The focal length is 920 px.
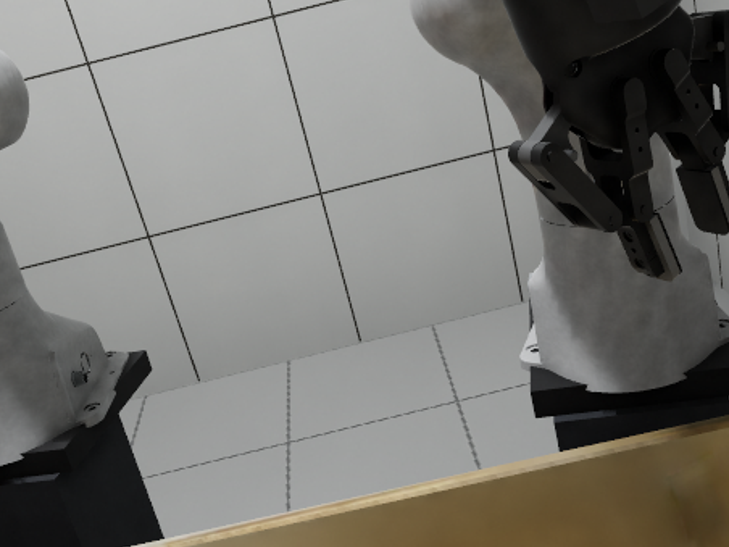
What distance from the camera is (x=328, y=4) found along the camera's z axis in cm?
224.6

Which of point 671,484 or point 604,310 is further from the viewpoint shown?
point 604,310

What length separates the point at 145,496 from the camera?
3.408 feet

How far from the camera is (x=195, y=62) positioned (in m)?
2.28

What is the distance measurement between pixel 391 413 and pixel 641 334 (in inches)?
60.77

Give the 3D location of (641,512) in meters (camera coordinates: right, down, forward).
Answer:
(0.162, 0.140, 0.542)

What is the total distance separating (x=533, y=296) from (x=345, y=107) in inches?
64.43

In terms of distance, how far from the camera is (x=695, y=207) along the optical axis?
18.53 inches

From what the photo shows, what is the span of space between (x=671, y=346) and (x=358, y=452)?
1.46 metres

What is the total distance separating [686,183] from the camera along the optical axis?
466mm

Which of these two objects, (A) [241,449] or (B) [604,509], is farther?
(A) [241,449]

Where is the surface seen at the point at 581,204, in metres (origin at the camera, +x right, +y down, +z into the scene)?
(0.098, -0.031, 0.414)

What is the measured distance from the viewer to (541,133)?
16.14 inches

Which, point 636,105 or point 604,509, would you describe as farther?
point 604,509

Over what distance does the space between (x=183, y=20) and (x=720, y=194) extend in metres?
1.97

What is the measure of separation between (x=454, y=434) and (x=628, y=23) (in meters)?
1.78

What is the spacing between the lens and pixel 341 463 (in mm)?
2100

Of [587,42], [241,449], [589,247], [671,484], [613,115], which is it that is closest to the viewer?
[587,42]

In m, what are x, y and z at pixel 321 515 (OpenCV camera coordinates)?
(-0.025, 0.142, 0.544)

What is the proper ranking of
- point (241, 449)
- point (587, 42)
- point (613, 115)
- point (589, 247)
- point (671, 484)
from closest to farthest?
point (587, 42) → point (613, 115) → point (671, 484) → point (589, 247) → point (241, 449)

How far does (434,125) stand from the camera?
7.822 ft

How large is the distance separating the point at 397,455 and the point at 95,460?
1200 mm

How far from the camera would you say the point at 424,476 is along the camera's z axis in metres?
1.99
